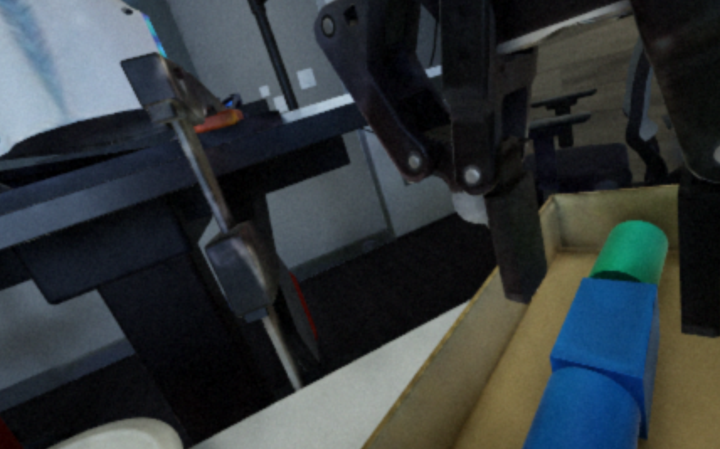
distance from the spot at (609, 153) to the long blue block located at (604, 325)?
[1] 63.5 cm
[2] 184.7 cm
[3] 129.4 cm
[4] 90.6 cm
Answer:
3
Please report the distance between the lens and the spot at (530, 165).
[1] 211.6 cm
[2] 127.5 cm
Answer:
2
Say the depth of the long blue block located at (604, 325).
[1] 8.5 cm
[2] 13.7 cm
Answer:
2
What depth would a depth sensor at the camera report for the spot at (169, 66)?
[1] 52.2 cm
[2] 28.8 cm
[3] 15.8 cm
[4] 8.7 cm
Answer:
3
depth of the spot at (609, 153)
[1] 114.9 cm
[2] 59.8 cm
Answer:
1
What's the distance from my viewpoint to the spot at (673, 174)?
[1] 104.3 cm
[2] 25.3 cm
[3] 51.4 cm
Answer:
1
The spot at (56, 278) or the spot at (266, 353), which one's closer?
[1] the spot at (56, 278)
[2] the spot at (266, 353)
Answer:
1
